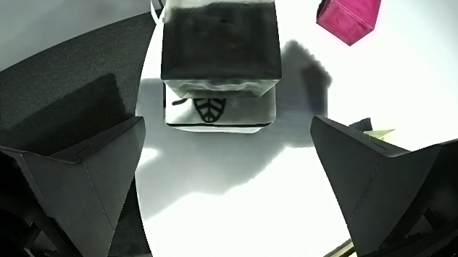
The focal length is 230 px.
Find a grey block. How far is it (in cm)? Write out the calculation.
Position in the image: (220, 27)
Edges: (162, 38), (278, 38)
Size in pixels = 278 - 162 = 116 px
Physical size ≈ 5.4 cm
Distance from the camera = focal length * physical size / size in pixels = 230 * 5.4 / 116 = 10.7 cm
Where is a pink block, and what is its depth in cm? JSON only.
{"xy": [356, 14], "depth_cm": 19.0}
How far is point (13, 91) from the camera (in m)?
1.00
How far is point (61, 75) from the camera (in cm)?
101.3
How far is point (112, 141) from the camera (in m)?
0.08
